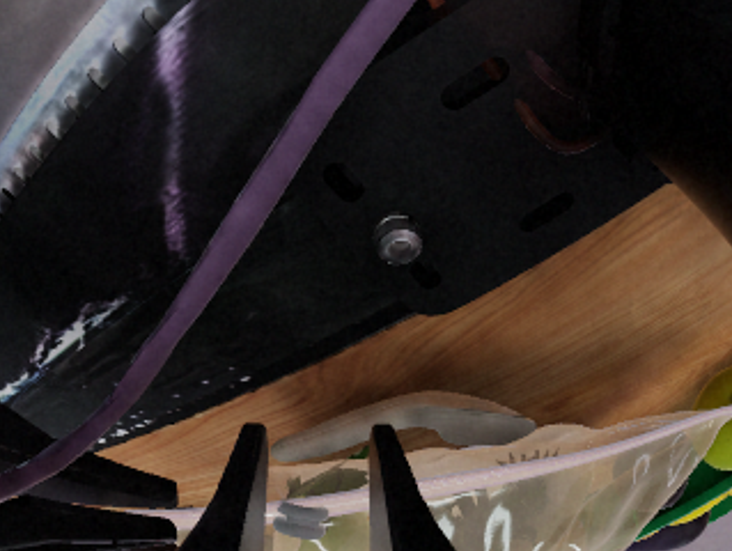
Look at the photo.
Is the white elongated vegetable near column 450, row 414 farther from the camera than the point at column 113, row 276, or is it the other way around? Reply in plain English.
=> Looks like the white elongated vegetable near column 450, row 414.
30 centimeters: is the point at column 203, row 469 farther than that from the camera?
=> No
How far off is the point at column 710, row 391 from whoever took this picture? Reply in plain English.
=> The point at column 710, row 391 sits about 22.1 centimeters away.
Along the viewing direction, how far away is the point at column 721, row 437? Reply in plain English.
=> It's 19.9 centimeters away.
